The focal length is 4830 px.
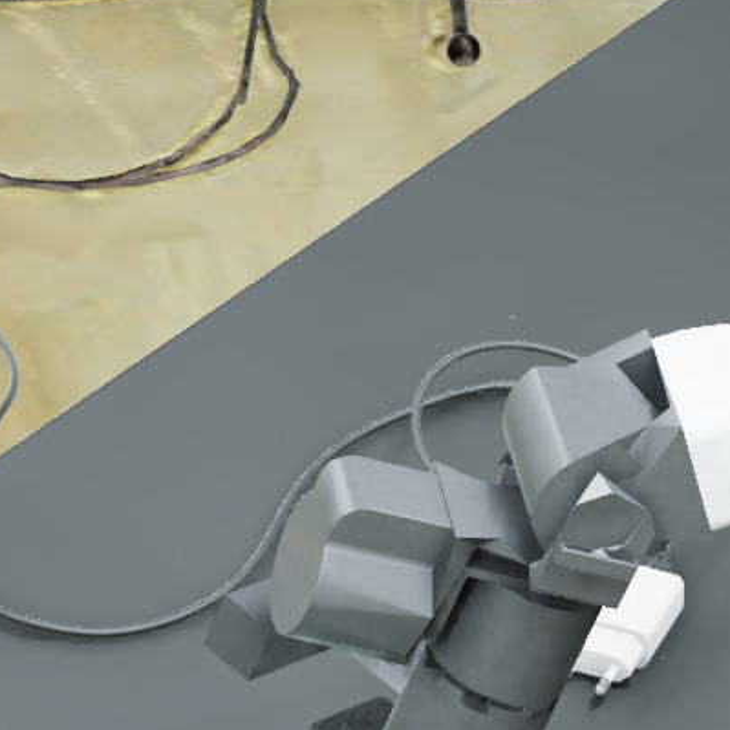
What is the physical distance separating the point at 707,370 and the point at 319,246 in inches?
29.84

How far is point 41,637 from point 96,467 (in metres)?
0.139

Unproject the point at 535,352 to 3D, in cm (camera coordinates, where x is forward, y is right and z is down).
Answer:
(247.3, 8.7, -0.7)

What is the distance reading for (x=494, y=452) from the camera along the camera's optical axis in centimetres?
240.0

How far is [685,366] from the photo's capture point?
5.976 ft

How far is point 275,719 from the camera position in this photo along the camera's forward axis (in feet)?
7.304

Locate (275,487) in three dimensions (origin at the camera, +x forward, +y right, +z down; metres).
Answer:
(2.376, -0.044, 0.060)

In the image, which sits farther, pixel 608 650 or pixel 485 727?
pixel 608 650

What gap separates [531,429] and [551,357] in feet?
2.117

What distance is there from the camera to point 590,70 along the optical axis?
270.4 cm

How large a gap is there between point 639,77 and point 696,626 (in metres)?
0.501

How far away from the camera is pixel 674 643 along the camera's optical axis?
89.51 inches

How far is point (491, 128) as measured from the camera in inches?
104.43

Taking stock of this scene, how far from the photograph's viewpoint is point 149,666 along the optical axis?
7.411 ft

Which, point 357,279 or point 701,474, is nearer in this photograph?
point 701,474

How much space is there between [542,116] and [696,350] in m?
0.846

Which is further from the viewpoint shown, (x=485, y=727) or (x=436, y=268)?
(x=436, y=268)

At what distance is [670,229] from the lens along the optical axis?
2.568 m

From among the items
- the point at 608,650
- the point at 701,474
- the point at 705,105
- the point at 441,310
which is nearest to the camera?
the point at 701,474

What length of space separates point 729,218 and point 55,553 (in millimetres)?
455

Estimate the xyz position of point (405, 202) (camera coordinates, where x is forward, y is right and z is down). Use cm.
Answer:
(259.1, 2.2, -8.7)

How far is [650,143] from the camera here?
2.640m

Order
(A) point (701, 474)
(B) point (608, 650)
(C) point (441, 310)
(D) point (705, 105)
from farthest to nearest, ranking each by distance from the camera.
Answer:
(D) point (705, 105), (C) point (441, 310), (B) point (608, 650), (A) point (701, 474)
